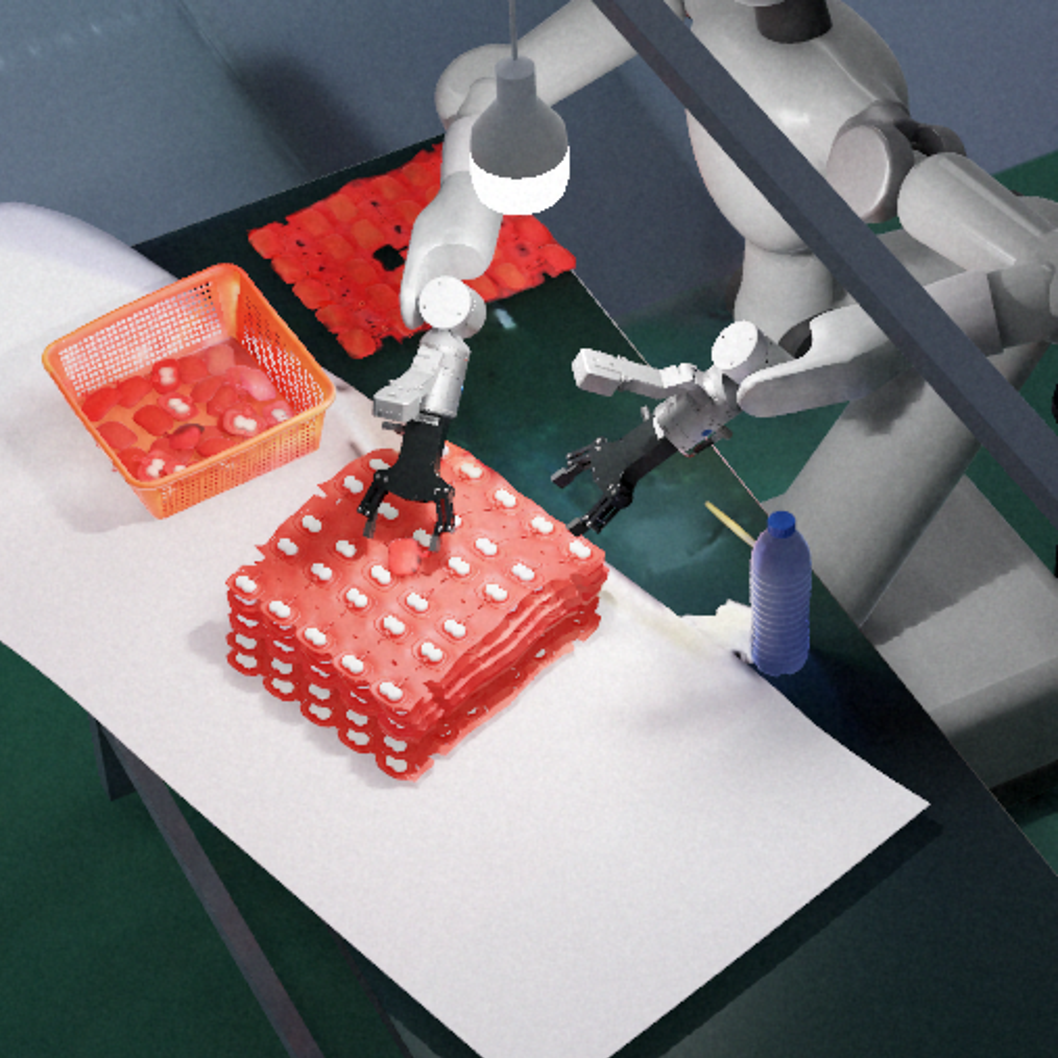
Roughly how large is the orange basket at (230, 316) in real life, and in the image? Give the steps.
Physical size ≈ 27.7 cm
Edges: (95, 440), (298, 338)
Apparent size = √((298 - 95)² + (440 - 338)²) = 227 px
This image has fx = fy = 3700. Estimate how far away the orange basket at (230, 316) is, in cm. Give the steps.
Depth = focal length × physical size / apparent size = 3700 × 27.7 / 227 = 451.5 cm
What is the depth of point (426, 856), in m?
3.960
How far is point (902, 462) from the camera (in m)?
4.633
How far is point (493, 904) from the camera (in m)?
3.907
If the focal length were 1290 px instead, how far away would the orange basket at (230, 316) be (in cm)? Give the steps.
Depth = focal length × physical size / apparent size = 1290 × 27.7 / 227 = 157.4 cm
